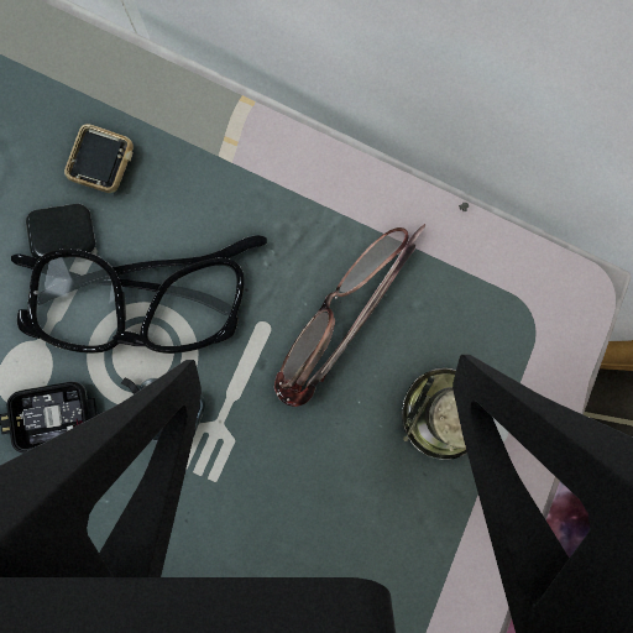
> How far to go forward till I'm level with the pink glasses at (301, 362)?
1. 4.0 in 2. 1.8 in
1
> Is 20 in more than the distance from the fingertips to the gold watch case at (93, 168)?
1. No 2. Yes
2
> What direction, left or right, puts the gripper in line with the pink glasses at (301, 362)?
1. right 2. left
2
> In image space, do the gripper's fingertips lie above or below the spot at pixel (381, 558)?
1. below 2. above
2
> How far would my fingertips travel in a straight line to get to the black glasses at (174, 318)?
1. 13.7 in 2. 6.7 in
2
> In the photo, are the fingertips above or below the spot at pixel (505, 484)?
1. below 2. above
2
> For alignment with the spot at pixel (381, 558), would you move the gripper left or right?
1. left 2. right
2
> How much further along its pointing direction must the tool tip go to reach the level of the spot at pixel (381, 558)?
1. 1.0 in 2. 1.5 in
2
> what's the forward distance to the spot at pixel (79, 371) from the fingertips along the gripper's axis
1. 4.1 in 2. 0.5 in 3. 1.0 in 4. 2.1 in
1
